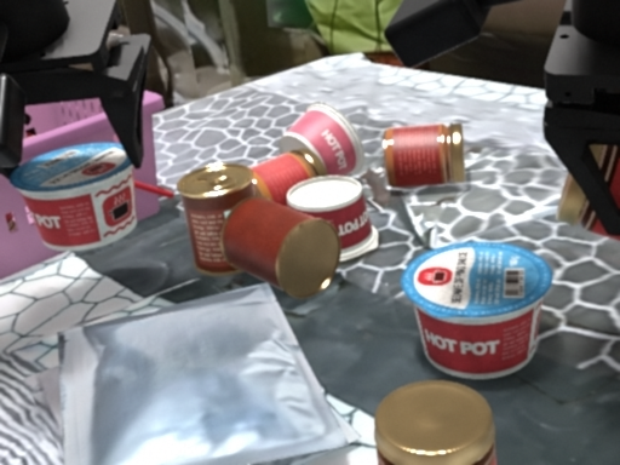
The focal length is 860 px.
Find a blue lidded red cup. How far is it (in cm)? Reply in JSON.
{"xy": [97, 187], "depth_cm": 52.9}
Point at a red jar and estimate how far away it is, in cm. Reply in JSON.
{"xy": [411, 155], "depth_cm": 67.5}
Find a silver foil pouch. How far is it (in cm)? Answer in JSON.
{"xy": [144, 389], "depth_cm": 43.3}
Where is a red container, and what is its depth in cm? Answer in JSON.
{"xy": [204, 225], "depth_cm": 59.4}
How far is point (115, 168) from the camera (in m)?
0.540
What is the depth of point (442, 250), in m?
0.506
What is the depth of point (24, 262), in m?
0.658
